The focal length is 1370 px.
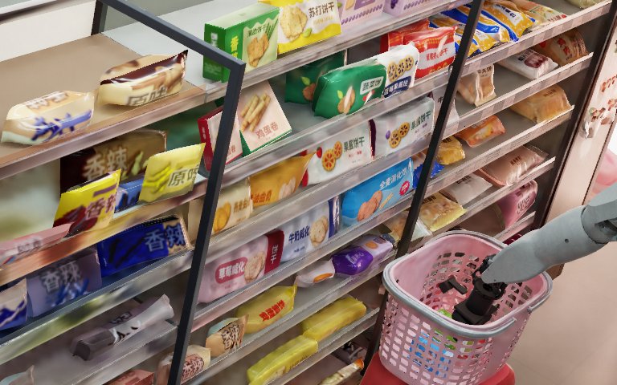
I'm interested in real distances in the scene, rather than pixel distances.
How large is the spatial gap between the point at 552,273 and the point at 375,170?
1643 mm

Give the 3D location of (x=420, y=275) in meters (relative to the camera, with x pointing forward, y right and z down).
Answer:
(3.362, 0.274, 0.203)

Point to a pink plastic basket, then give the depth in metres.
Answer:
[502, 337], 3.200 metres

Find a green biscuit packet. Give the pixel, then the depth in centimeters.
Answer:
(347, 85), 290.4 centimeters

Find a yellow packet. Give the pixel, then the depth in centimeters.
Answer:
[175,164], 244.5 centimeters

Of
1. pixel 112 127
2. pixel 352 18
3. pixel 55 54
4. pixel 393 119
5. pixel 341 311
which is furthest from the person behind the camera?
pixel 341 311

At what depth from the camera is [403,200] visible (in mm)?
3418

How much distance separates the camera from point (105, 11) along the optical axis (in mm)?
2648

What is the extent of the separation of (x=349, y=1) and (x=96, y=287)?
83.8 cm

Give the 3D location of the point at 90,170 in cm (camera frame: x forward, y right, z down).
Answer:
(239.4, -38.0, -3.8)

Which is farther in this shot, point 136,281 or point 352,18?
point 352,18

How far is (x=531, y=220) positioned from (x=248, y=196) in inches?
67.57

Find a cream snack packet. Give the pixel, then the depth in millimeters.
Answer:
[27,123], 2220 millimeters

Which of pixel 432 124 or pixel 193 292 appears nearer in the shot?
pixel 193 292

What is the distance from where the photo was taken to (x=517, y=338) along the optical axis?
10.848 feet

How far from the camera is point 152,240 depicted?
259.8 centimetres

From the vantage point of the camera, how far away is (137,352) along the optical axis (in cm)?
268.6

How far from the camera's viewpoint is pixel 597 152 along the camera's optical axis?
4.444m

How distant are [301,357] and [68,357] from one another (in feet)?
2.792

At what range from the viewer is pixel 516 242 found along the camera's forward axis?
3078mm

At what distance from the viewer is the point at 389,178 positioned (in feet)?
10.845
